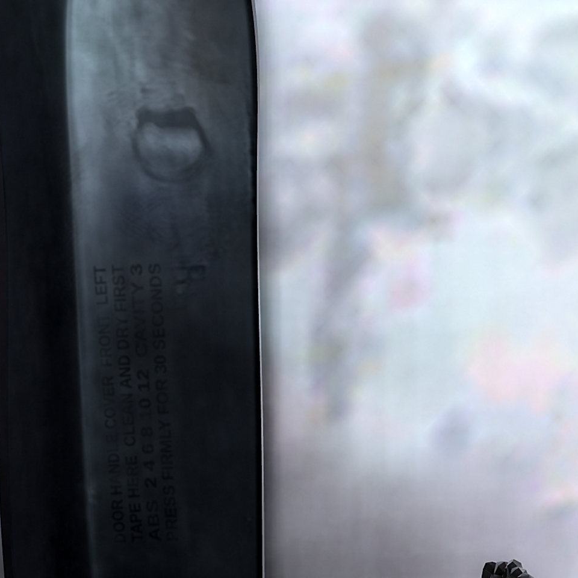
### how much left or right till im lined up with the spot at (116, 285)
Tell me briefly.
About 0.011 metres left.

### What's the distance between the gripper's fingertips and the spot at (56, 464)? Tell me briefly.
0.035 metres from the fingertips.

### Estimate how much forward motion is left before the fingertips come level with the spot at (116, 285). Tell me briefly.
About 0.037 metres.

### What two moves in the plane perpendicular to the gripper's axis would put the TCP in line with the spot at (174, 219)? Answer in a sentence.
Move the gripper 0.002 metres left and 0.039 metres up.

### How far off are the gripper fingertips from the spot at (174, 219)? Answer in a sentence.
Distance is 0.055 metres.

